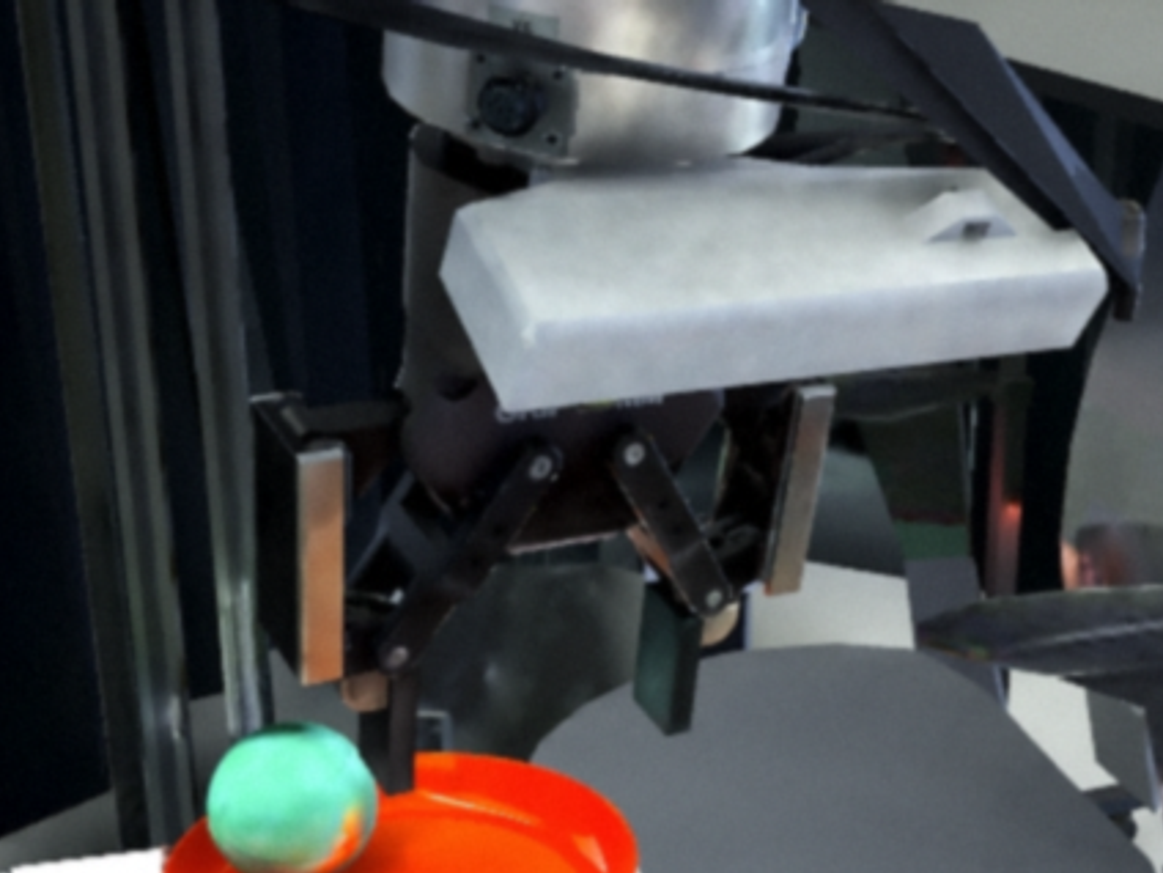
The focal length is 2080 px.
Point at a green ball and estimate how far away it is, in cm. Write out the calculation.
Location: (283, 838)
Edges: (233, 745), (350, 862)
Span in pixels = √((350 - 233)² + (862 - 745)²) = 165 px
Actual span ≈ 6.6 cm
Distance from the camera = focal length × actual span / span in pixels = 2080 × 6.6 / 165 = 83.2 cm
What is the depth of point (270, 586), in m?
0.487
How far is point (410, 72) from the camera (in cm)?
43.4
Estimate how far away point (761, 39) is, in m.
0.433
